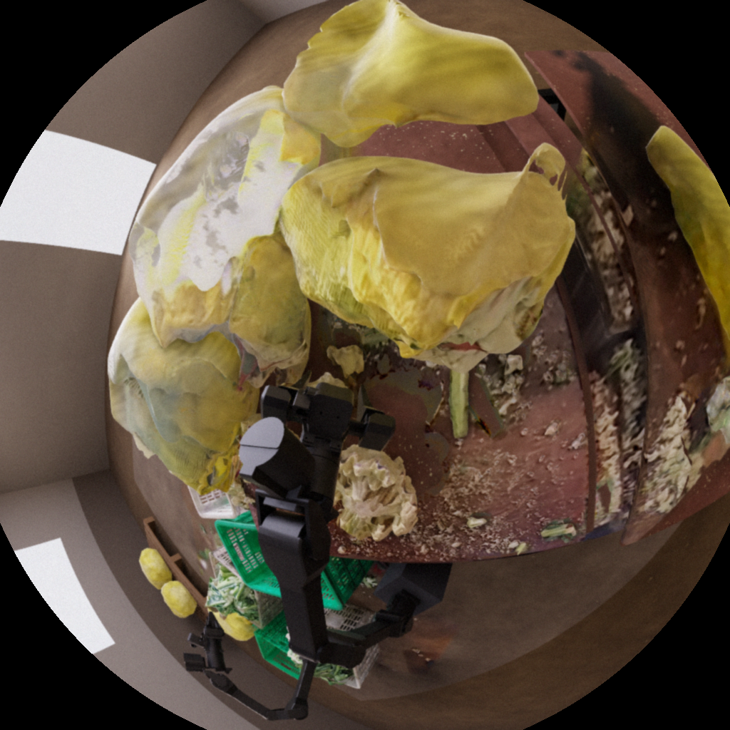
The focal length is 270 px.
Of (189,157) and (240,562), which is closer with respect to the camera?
(189,157)

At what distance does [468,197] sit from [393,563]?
2.992 feet

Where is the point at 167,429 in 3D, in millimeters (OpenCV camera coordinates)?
(-402, 131, 446)

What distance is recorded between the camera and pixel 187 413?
1.549 feet

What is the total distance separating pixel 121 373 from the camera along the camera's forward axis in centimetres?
40.5

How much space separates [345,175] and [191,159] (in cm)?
27.6

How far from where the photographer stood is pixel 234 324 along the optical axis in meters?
0.447

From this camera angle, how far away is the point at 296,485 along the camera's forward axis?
249 mm

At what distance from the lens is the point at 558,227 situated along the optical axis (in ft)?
0.691

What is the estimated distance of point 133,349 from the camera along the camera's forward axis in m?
0.375

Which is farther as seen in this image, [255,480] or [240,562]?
[240,562]

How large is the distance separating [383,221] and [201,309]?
0.363 meters

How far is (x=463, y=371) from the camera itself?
35.6 cm

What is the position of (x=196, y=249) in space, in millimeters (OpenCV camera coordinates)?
(-290, -199, 380)

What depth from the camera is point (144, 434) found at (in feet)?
1.562

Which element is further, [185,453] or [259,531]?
[185,453]

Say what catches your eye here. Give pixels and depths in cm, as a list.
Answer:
- green plastic basket (257, 584): 83.9 cm
- green leaf stalk (455, 395): 47.5 cm

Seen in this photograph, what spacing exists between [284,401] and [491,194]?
0.341 meters
